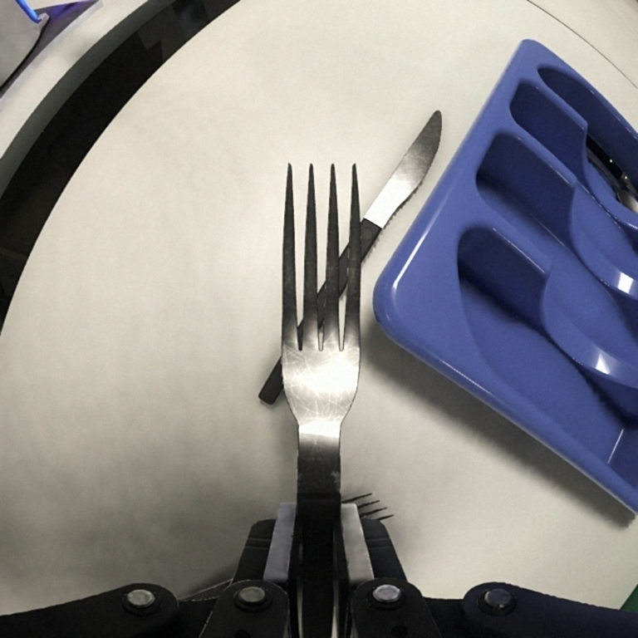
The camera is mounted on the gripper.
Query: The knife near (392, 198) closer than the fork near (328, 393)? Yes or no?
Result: no
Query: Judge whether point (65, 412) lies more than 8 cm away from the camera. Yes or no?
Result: yes
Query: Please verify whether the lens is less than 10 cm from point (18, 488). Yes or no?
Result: no
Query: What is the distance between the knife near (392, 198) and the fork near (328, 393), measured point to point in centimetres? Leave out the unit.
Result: 13.2
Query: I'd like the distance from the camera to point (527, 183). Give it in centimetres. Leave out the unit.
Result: 15.5
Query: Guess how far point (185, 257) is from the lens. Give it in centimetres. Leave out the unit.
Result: 17.0
